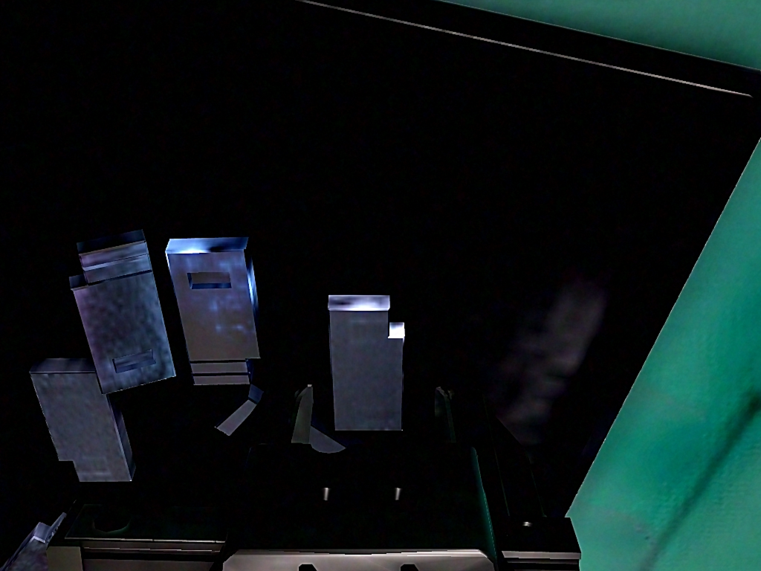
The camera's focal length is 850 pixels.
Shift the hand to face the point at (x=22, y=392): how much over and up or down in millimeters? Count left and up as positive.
(94, -8)
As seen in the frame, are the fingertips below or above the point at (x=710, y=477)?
above
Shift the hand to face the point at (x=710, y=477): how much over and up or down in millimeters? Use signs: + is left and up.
(-102, -44)
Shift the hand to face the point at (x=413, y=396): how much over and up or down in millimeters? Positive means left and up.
(-12, -10)
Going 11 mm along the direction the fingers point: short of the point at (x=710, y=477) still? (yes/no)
yes
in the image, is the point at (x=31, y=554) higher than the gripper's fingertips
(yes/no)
no
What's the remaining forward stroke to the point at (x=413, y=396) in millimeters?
14
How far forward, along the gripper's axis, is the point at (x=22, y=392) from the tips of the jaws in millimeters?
14
